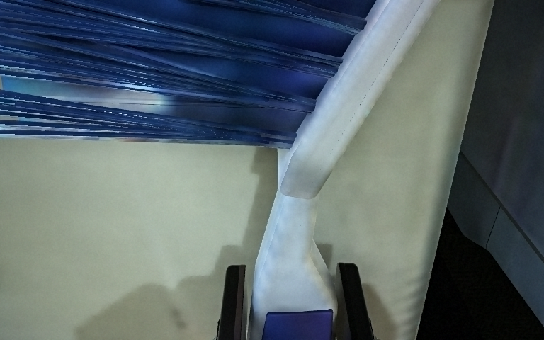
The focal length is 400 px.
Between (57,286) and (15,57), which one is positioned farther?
(57,286)

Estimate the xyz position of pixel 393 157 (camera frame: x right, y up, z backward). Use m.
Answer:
(0.041, 0.004, -0.136)

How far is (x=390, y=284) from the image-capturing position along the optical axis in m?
0.170

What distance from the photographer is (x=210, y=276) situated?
0.168 metres

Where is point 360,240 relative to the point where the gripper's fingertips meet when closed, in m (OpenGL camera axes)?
(0.028, 0.012, -0.020)

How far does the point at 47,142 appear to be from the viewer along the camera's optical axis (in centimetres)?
13.4

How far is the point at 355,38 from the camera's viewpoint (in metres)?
0.073

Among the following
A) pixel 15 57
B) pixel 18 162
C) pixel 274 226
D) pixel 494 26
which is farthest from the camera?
pixel 494 26

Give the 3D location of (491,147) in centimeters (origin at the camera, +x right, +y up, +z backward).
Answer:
(15.2, 1.5, -27.8)

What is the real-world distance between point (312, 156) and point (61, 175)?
0.334 ft

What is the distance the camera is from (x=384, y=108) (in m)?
0.127

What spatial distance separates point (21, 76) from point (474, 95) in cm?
30.5

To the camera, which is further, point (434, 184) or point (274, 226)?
point (434, 184)

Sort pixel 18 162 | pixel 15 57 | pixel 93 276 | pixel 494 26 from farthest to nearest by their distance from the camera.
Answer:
pixel 494 26 > pixel 93 276 > pixel 18 162 > pixel 15 57

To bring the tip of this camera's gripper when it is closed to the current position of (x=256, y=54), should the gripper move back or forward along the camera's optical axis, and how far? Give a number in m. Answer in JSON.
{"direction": "back", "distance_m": 0.063}

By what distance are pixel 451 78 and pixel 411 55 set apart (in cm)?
1.5

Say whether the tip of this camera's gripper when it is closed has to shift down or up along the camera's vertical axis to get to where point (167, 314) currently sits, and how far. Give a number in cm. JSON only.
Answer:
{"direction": "down", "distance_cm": 2.6}

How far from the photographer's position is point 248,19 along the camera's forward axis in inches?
2.83

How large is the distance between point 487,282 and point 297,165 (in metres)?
1.713

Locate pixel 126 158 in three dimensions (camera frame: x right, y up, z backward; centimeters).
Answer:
(-5.0, 0.4, -13.7)

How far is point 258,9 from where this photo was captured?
69 millimetres

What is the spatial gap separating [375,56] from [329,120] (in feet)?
0.046

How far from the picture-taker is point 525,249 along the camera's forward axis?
0.243 metres

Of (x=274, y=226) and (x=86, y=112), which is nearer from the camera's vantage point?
(x=86, y=112)

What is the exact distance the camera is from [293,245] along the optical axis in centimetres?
10.1

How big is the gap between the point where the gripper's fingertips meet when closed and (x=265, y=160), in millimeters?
43

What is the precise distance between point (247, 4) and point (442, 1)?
68 millimetres
